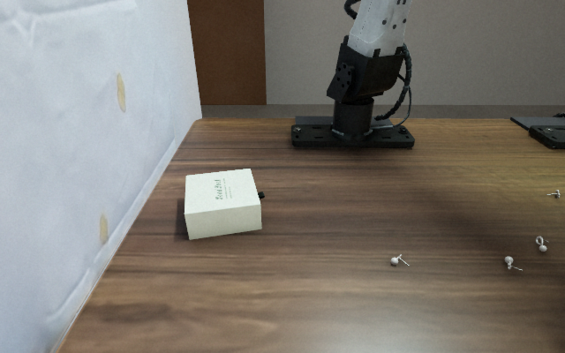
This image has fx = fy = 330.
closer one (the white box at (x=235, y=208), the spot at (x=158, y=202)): white box at (x=235, y=208)
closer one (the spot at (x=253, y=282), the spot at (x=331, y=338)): spot at (x=331, y=338)
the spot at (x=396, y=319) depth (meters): 0.267
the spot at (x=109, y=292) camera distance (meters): 0.290
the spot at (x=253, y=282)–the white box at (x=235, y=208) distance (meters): 0.079
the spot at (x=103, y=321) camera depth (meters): 0.266
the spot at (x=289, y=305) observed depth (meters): 0.279
